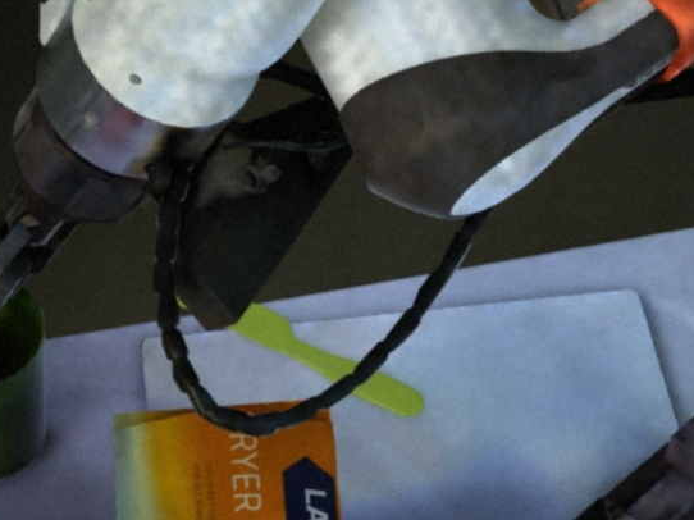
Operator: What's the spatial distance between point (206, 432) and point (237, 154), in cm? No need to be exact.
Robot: About 13 cm.
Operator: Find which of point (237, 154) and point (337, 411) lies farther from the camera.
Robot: Point (337, 411).
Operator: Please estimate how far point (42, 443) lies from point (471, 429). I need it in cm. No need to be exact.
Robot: About 24 cm.
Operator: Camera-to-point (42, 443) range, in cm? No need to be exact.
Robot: About 109 cm.
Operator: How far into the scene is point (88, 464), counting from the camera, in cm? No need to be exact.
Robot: About 109 cm.
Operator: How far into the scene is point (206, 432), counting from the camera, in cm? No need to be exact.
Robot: About 92 cm.
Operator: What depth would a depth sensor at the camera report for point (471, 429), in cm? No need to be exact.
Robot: About 110 cm.
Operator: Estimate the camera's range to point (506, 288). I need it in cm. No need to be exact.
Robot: About 117 cm.
